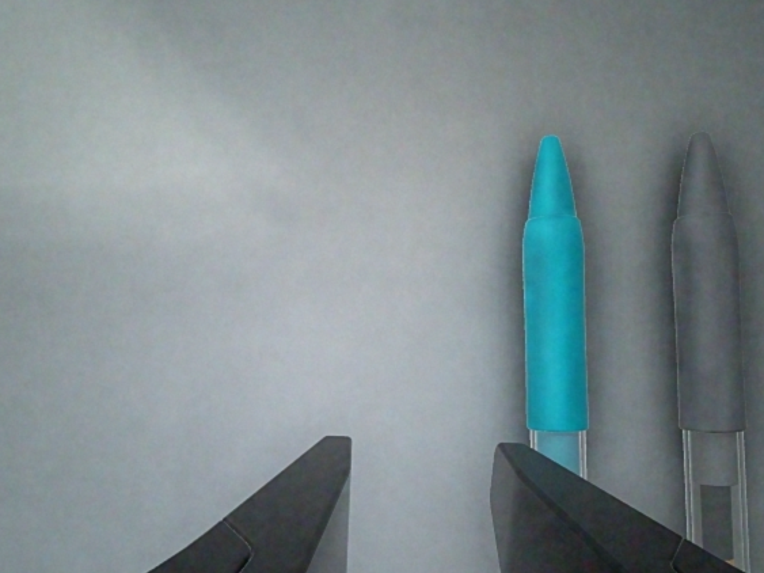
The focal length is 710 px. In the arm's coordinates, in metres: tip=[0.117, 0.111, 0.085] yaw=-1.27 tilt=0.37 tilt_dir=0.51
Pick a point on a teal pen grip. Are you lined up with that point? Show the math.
Teal pen grip: pixel (550, 182)
Going straight down, the gripper lands at: (418, 443)
Error right in the picture ≈ 0.024 m
Error up in the picture ≈ 0.052 m
Picture right, in the arm's axes = (cos(yaw), sin(yaw)) = (cos(-1.27), sin(-1.27)) = (0.296, -0.955)
Picture up, in the arm's axes = (-sin(yaw), cos(yaw)) = (0.955, 0.296)
Move = error right × picture right + error up × picture up = 0.024 × (0.296, -0.955) + 0.052 × (0.955, 0.296) = (0.057, -0.008) m
Target = tip + move = (0.117, 0.111) + (0.057, -0.008) = (0.174, 0.103) m
Length of the move = √(0.057² + (-0.008)²) = 0.058 m
Lined up (within 0.02 m)? 0.058 ≥ 0.02, so no
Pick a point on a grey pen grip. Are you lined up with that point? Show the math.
Grey pen grip: pixel (718, 303)
Going straight down, the gripper lands at: (418, 443)
Error right in the picture ≈ 0.054 m
Error up in the picture ≈ 0.029 m
Picture right, in the arm's axes = (cos(yaw), sin(yaw)) = (cos(-1.27), sin(-1.27)) = (0.296, -0.955)
Picture up, in the arm's axes = (-sin(yaw), cos(yaw)) = (0.955, 0.296)
Move = error right × picture right + error up × picture up = 0.054 × (0.296, -0.955) + 0.029 × (0.955, 0.296) = (0.044, -0.043) m
Target = tip + move = (0.117, 0.111) + (0.044, -0.043) = (0.161, 0.068) m
Length of the move = √(0.044² + (-0.043)²) = 0.062 m
Lined up (within 0.02 m)? 0.062 ≥ 0.02, so no
